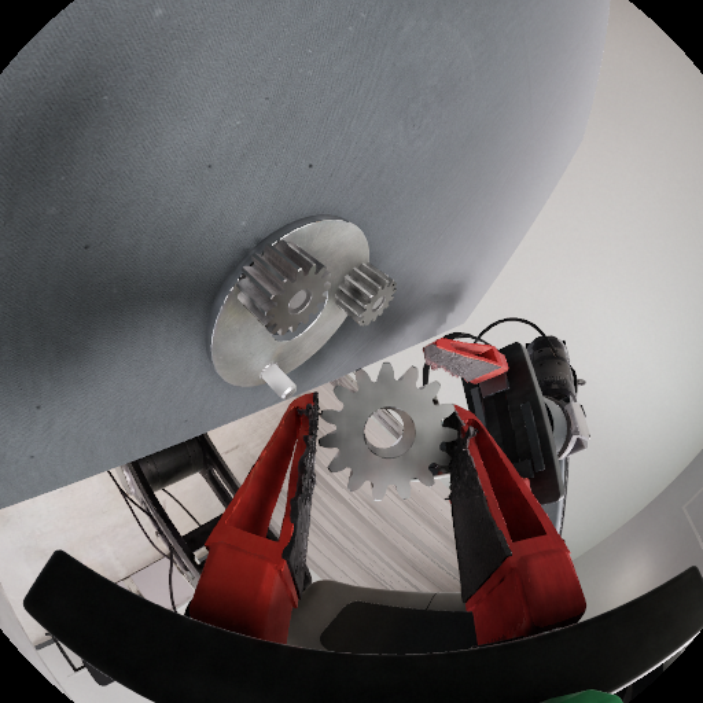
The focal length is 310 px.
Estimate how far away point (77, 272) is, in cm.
7.9
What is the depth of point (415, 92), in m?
0.137
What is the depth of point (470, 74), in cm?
15.0
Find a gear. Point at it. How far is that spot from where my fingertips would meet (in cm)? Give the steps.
Where the fingertips would meet: pixel (386, 416), depth ≈ 10.4 cm
Gear: pixel (416, 418), depth ≈ 8.8 cm
Ahead = object depth − fingertip depth = 8.8 − 10.4 = -1.6 cm
Right of the fingertips ≈ 0.7 cm
Down from the fingertips ≈ -0.3 cm
Distance = √(ahead² + right² + down²) = √((-1.6)² + 0.7² + (-0.3)²) = 1.8 cm
